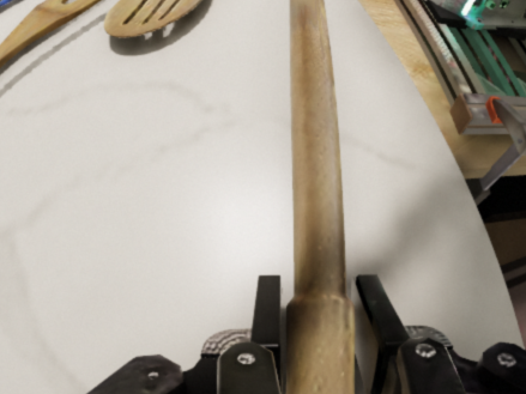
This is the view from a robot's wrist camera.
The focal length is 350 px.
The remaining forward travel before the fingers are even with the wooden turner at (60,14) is 12.7cm.
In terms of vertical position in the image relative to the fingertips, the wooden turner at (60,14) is further up.
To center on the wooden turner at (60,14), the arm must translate left.
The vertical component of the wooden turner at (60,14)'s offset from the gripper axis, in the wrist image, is 14.5cm up.
